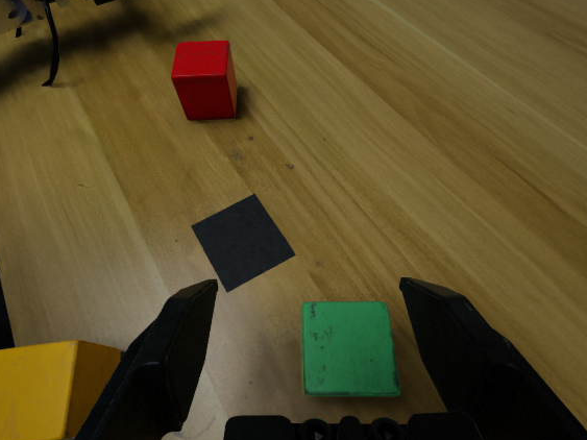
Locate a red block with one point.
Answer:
[193, 70]

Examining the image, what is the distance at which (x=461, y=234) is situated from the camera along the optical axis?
8.04 inches

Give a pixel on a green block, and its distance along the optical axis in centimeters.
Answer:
[328, 346], 13.0 centimeters

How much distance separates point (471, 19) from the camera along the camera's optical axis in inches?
12.67

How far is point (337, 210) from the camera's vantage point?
213mm

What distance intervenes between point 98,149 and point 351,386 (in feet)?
0.819

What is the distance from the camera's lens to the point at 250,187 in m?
0.223

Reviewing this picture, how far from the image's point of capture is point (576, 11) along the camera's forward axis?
32.6cm

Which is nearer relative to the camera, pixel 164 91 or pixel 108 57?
pixel 164 91

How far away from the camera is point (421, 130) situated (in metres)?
0.250

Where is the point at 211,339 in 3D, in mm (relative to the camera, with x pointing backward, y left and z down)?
(-169, 48, 70)

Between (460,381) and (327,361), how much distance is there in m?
0.057

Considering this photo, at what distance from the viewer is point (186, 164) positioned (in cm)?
23.3

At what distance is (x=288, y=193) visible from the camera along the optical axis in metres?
0.220

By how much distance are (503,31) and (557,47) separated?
47 mm

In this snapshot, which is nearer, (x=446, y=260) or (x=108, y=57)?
(x=446, y=260)

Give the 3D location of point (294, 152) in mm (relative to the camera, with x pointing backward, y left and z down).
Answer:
(-239, 0, -50)

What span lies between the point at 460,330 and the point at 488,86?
266 millimetres

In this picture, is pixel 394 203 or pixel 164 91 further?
pixel 164 91
